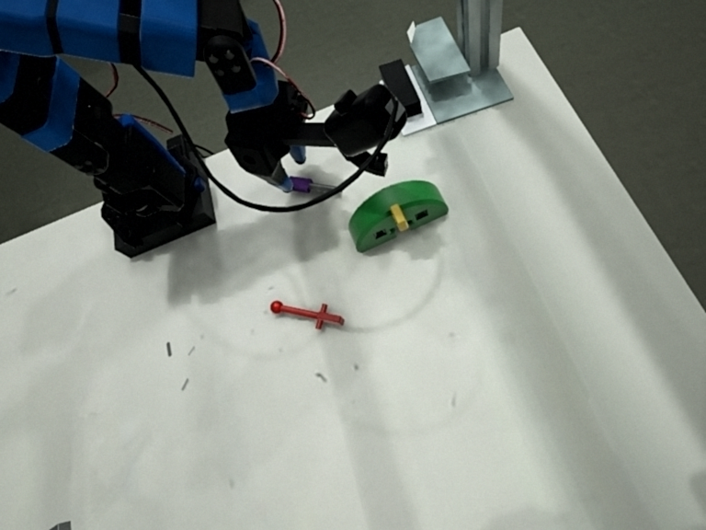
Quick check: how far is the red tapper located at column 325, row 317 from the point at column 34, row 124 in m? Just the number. 0.238
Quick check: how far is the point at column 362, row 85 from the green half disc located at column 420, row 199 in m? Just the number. 1.197
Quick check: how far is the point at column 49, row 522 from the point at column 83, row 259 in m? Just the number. 0.246
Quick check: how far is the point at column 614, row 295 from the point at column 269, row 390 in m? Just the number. 0.279
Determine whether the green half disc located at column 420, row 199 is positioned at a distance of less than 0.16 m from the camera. No.
